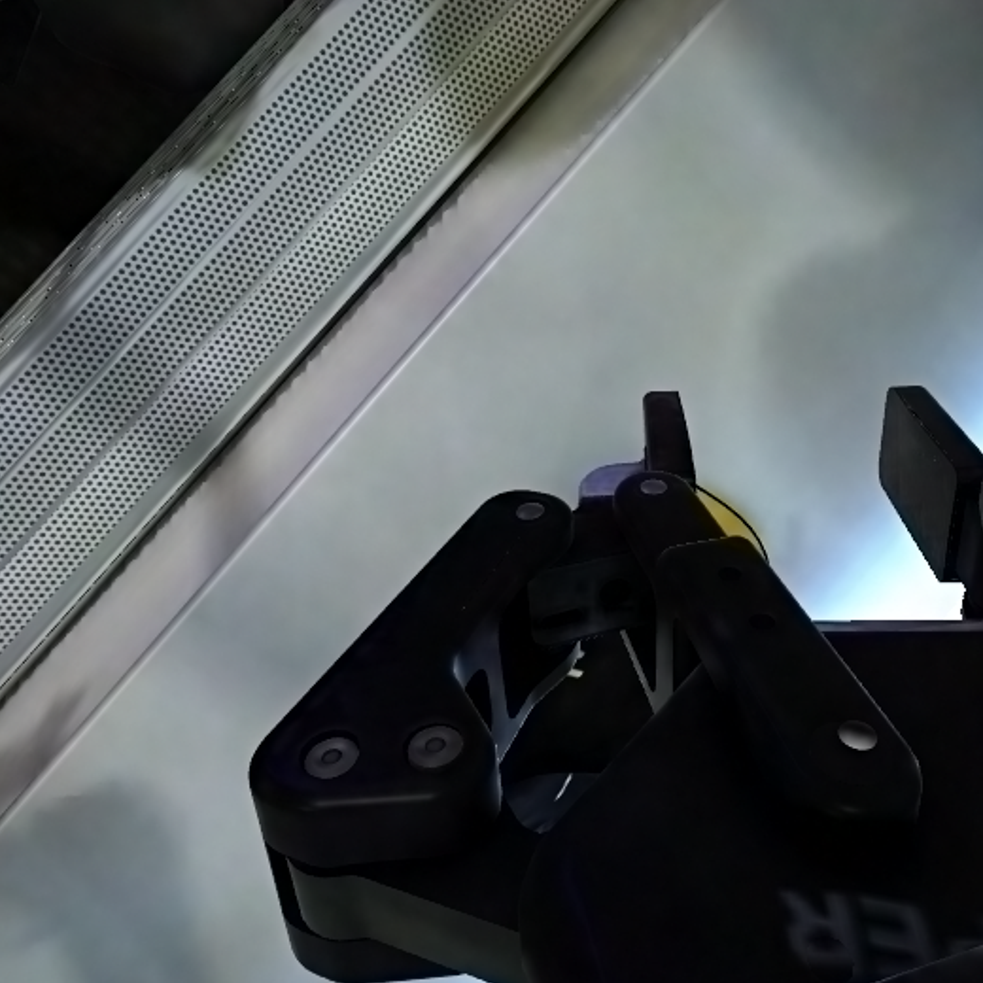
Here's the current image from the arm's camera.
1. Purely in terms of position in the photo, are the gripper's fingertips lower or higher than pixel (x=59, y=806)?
higher
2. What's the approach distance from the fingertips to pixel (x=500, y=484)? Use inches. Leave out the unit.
8.1
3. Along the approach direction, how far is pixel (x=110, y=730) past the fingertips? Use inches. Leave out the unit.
4.5
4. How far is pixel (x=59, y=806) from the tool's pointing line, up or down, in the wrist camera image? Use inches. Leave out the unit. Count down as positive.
9.4
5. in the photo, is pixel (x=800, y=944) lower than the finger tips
yes
